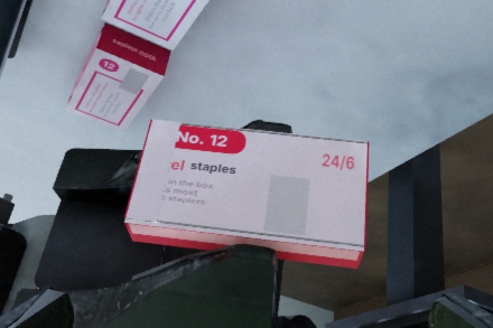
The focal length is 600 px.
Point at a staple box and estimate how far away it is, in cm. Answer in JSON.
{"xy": [241, 193], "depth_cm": 17.3}
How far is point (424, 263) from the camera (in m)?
0.627
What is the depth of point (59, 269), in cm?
24.7
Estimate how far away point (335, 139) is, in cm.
18.1
